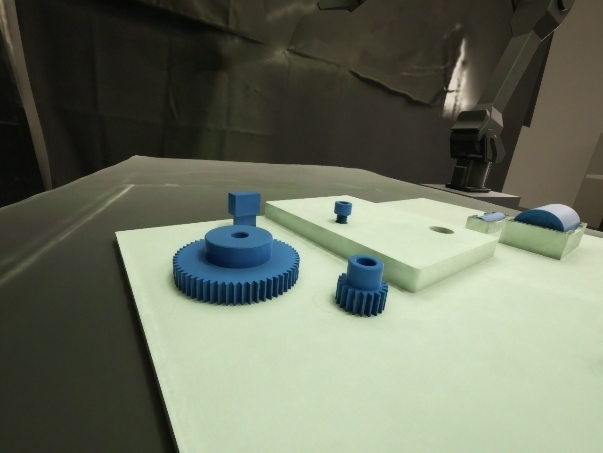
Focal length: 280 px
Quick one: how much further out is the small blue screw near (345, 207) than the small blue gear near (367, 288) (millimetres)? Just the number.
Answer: 77
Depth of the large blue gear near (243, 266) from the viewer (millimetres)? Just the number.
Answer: 127
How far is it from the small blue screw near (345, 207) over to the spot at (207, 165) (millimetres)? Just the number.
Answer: 527
